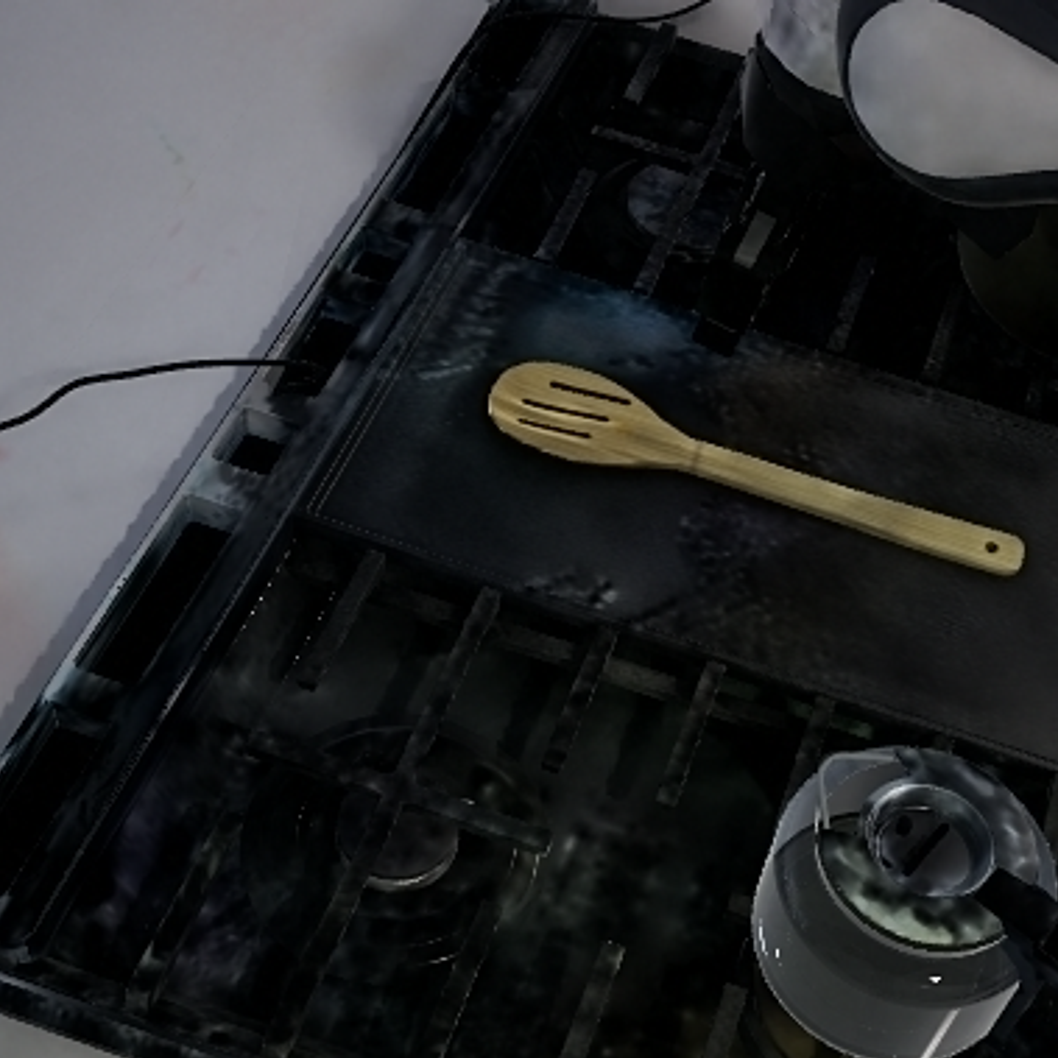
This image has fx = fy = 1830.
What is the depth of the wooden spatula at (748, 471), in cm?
98.4
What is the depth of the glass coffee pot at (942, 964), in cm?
76.8
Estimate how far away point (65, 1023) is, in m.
0.779
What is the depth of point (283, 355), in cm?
100.6
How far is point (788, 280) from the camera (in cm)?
116.0
